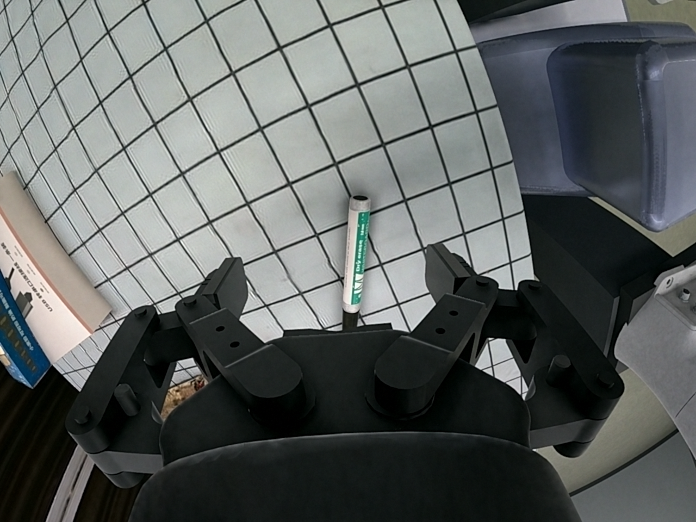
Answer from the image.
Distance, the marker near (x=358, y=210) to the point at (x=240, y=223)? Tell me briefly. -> Somewhere around 3.9 inches.
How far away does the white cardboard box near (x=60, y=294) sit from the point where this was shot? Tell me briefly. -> Roughly 9.6 inches from the viewpoint.
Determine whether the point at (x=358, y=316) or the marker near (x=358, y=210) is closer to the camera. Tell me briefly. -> That would be the marker near (x=358, y=210).
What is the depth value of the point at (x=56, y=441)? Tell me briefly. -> It's about 15.1 inches away.
